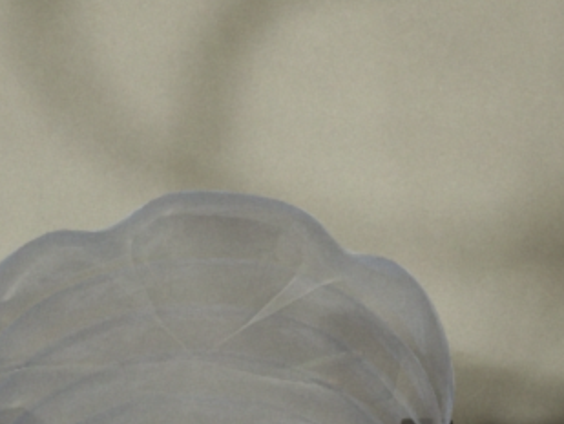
Q1. how far away is pixel <422, 233> from pixel <510, 275>
Report lengths in cm. Digits only.
A1. 2.1

Q2. how far away is pixel <552, 317> from pixel <2, 187>
Report lengths in cm. Digits only.
A2. 11.3

Q3. how far away is pixel <249, 121> from pixel <145, 68>
Report lengths in cm. Digits only.
A3. 2.1

